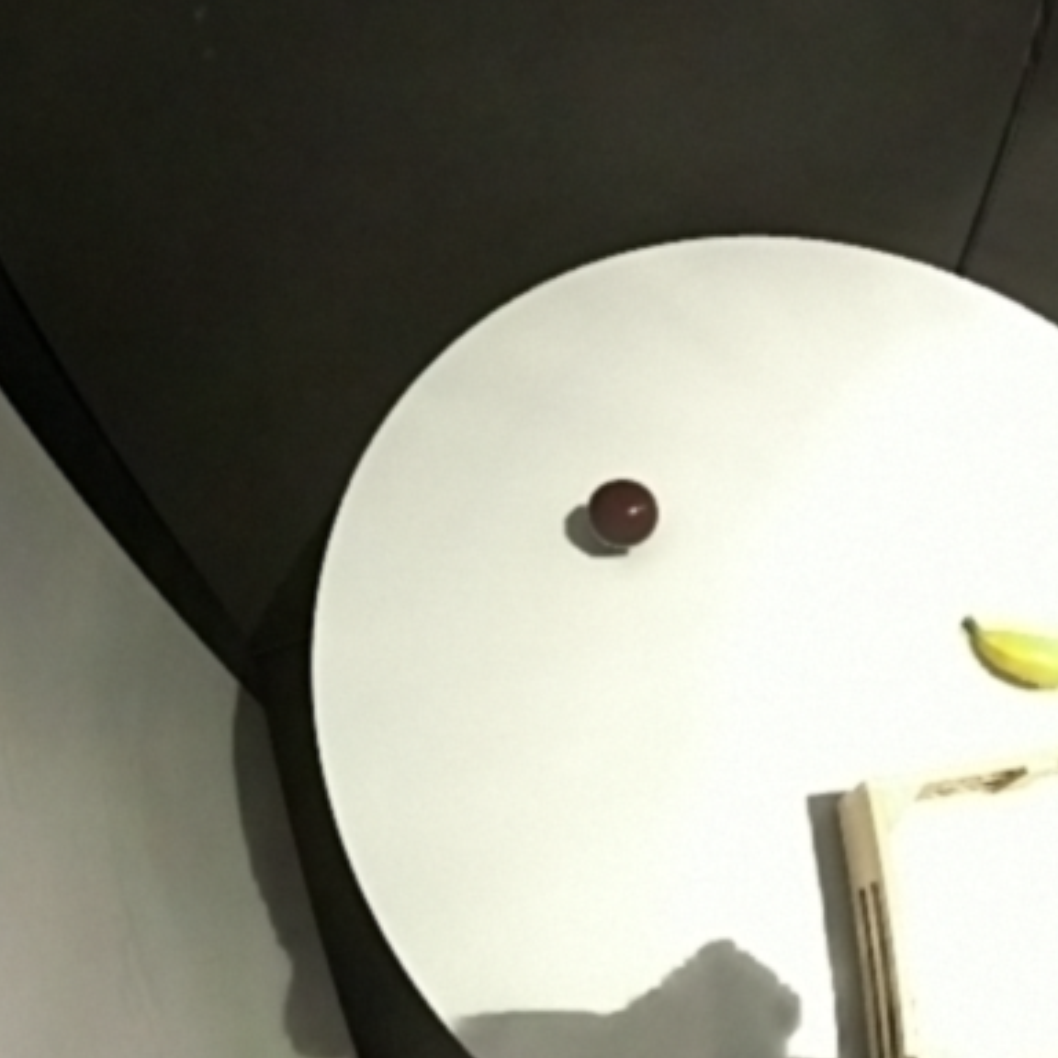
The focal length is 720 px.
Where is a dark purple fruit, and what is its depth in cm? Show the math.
Position in the image: (618, 524)
Edges: (587, 513), (658, 513)
Size in pixels = 658 - 587 = 71 px
Physical size: about 5.2 cm
Depth = focal length * physical size / size in pixels = 720 * 5.2 / 71 = 52.7 cm
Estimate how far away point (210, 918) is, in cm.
70.5
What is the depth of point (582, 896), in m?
0.419
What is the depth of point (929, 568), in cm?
52.5
